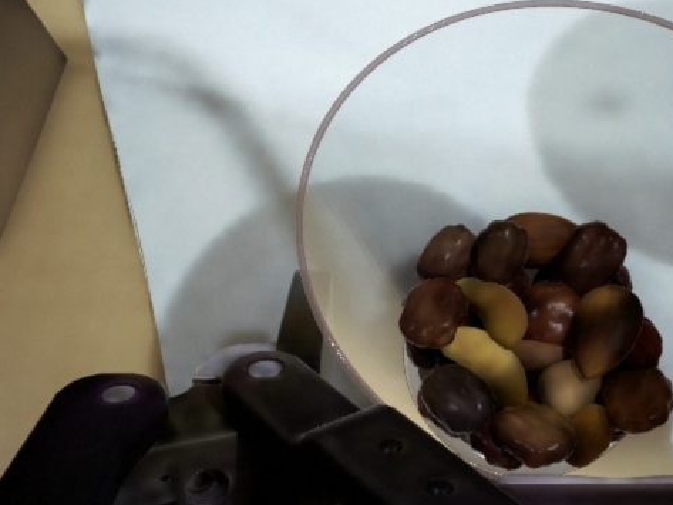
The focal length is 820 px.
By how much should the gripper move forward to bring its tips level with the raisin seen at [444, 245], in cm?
0.7 centimetres.
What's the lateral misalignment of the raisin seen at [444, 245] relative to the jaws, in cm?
Left by 1.5 centimetres.
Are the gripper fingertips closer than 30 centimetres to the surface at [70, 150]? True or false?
True.
